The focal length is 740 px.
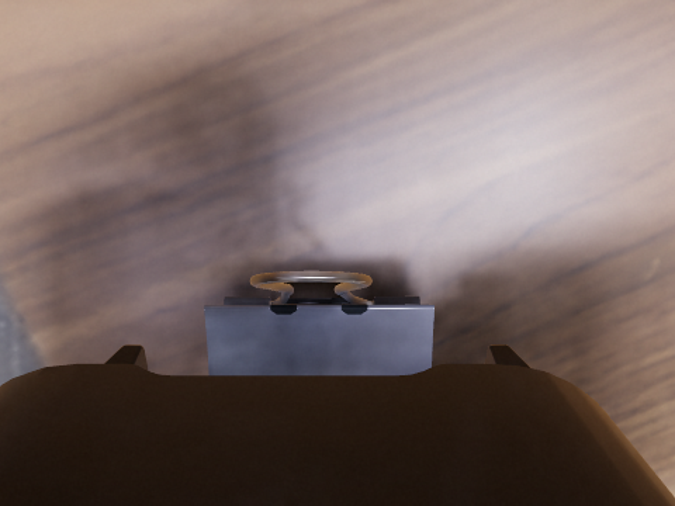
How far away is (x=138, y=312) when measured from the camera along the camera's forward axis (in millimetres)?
195

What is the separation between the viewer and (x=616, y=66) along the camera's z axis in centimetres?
18.1

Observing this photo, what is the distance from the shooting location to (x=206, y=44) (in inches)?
7.07

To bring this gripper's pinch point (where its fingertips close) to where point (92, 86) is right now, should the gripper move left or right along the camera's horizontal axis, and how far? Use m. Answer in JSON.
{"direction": "left", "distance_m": 0.056}

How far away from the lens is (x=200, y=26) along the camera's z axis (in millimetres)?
179

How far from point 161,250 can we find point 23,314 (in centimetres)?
4.1

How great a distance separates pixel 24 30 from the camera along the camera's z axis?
0.179 meters

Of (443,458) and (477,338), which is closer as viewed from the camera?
(443,458)

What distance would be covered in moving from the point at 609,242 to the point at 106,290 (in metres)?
0.132

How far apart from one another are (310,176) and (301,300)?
3.2cm

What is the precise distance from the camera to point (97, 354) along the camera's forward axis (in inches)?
7.77

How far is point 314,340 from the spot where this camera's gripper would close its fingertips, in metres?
0.006

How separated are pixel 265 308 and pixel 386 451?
125mm

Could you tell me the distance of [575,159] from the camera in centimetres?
18.6

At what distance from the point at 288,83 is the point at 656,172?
0.095 meters

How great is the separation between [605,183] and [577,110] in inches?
0.79

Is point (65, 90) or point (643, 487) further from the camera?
point (65, 90)

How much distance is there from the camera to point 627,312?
0.639 ft

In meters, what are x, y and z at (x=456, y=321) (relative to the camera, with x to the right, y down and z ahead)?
(0.031, 0.018, 0.195)

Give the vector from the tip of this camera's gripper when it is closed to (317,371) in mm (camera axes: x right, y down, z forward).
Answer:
(0, 3, 6)

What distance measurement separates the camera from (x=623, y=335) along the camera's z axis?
19.6 cm

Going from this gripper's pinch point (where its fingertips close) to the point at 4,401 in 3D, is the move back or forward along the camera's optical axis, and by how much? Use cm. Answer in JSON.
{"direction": "back", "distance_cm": 11.6}

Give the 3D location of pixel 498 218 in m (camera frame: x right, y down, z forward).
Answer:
(0.041, -0.009, 0.189)

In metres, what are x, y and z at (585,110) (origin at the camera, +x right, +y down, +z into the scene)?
(0.061, -0.035, 0.183)

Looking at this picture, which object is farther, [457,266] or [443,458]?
[457,266]
